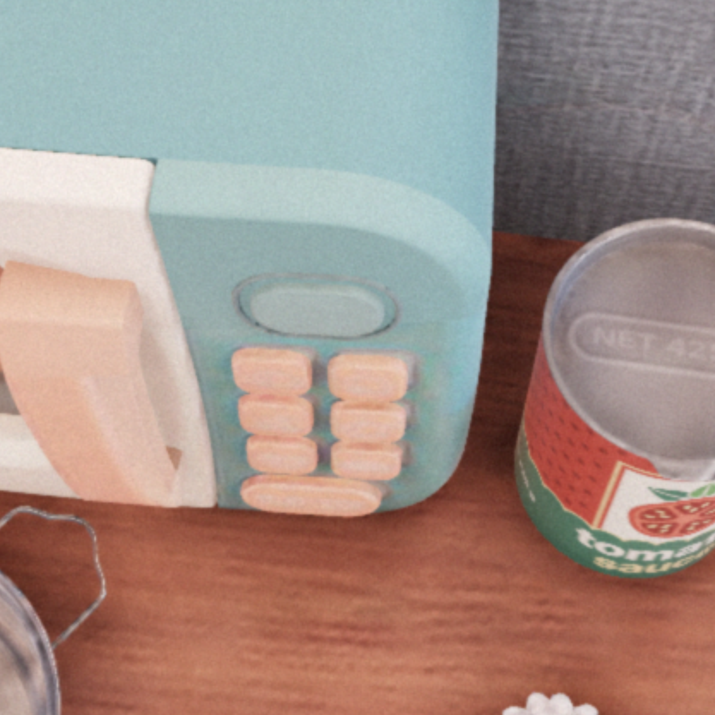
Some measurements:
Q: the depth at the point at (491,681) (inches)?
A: 14.2
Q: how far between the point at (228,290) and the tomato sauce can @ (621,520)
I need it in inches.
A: 4.9
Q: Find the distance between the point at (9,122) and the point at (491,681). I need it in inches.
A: 7.6
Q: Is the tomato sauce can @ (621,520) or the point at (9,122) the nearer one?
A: point at (9,122)
